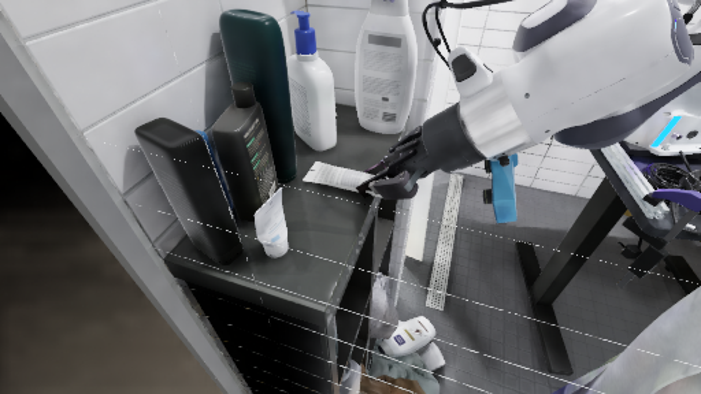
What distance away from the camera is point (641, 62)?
259 mm

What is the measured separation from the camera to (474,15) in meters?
1.454

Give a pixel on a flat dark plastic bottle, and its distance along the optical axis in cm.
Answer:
(233, 145), 36.2 cm

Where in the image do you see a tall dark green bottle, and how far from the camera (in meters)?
(241, 47), 0.376 meters

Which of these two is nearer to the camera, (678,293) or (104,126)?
(104,126)

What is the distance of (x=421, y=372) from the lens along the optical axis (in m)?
1.124

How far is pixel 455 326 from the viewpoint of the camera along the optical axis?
51.20 inches

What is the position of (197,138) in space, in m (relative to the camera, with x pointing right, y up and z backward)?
(-0.138, 0.053, -0.300)

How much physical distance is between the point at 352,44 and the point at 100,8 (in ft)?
1.364

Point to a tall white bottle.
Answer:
[384,36]

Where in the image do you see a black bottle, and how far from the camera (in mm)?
(204,199), 329 mm

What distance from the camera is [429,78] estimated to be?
23.79 inches

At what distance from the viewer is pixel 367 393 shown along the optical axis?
2.729ft

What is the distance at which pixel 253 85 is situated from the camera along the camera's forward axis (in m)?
0.403

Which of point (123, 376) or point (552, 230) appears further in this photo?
point (552, 230)

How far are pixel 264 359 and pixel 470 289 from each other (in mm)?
1107

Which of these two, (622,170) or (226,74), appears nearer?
(226,74)

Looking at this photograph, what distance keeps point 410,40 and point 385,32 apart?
0.039 metres

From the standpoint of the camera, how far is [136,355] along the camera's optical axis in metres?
1.280

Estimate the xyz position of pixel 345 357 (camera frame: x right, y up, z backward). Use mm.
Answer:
(-9, -288, -593)

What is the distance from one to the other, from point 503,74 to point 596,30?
77 mm
